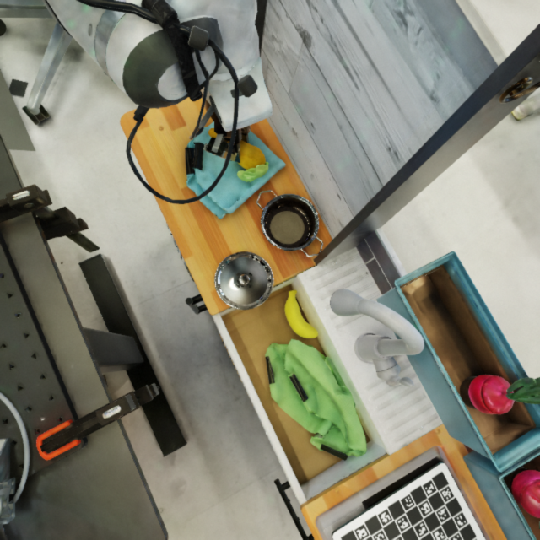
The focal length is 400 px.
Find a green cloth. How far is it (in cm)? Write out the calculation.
Location: (296, 393)
Edge pixels: (281, 344), (347, 456)
Size in the image = sqrt((347 - 281)**2 + (456 - 344)**2) = 130 px
True size ~ 22.6 cm
Depth = focal length * true size / size in the image = 400 * 22.6 / 130 = 69.5 cm
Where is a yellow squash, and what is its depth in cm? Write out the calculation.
Location: (247, 150)
Edge pixels: (250, 182), (255, 145)
Size in the image = sqrt((255 - 250)**2 + (182 - 145)**2) = 37 px
True size ~ 6.0 cm
Depth = focal length * true size / size in the image = 400 * 6.0 / 37 = 64.9 cm
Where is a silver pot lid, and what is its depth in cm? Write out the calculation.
Location: (244, 271)
Edge pixels: (214, 280), (273, 280)
Size in the image = 273 - 214 = 59 px
True size ~ 9.8 cm
Depth = focal length * true size / size in the image = 400 * 9.8 / 59 = 66.4 cm
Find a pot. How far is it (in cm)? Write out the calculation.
Location: (291, 213)
Edge pixels: (261, 228), (318, 218)
Size in the image = sqrt((318 - 261)**2 + (228 - 218)**2) = 58 px
True size ~ 9.9 cm
Depth = focal length * true size / size in the image = 400 * 9.9 / 58 = 68.3 cm
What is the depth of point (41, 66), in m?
1.200
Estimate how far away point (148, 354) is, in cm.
117.7
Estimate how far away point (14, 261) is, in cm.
47.6
